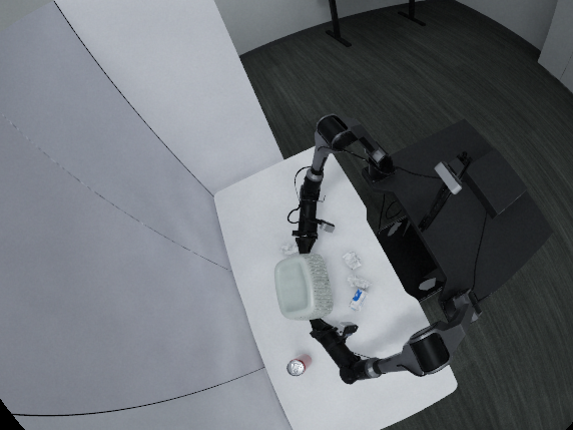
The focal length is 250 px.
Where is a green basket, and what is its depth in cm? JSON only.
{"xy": [294, 301], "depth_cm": 67.0}
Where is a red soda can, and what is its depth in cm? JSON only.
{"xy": [302, 364], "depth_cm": 61.2}
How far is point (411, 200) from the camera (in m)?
0.91
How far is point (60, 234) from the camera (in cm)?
26.8
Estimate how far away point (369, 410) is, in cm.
58.6
